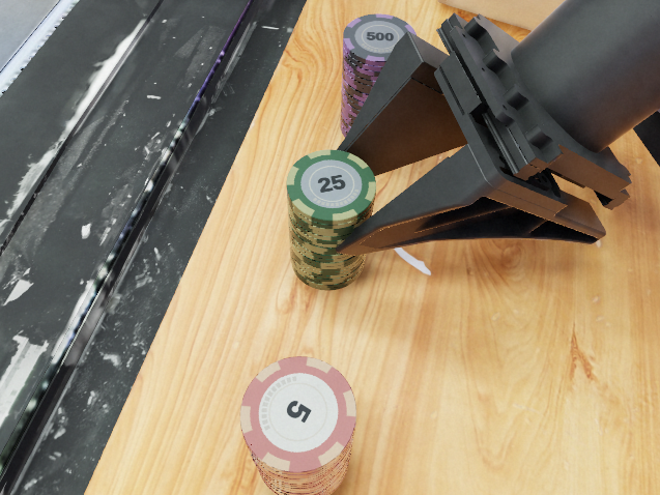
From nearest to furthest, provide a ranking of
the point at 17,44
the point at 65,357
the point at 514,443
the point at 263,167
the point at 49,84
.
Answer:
the point at 514,443 → the point at 65,357 → the point at 263,167 → the point at 49,84 → the point at 17,44

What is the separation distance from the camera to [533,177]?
21.7 centimetres

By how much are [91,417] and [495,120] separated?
225 mm

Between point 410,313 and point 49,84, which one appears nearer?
point 410,313

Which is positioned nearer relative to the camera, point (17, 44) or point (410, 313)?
point (410, 313)

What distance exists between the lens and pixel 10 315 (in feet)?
0.92

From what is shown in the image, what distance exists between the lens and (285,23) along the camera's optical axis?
42.9 centimetres

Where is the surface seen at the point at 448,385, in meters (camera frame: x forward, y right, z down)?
(0.265, 0.056, 0.065)

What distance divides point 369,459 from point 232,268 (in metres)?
0.12

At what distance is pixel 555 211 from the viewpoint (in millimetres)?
226

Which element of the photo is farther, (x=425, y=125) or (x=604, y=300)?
(x=604, y=300)

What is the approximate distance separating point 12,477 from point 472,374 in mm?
212

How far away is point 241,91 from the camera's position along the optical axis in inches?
15.31

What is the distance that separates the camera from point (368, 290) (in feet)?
0.96

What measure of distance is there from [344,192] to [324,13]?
0.735ft

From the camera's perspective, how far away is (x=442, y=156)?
341mm

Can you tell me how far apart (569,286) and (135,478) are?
0.23 meters

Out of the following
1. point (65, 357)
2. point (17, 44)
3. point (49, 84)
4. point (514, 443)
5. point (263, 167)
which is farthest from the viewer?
point (17, 44)

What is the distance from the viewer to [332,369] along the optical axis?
0.654 feet

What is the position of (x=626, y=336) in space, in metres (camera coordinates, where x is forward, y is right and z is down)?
(0.278, 0.148, 0.044)

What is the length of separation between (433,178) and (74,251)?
19.5 centimetres

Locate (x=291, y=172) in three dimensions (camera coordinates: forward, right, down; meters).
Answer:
(0.249, -0.017, -0.033)

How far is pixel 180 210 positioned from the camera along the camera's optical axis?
1.099 ft
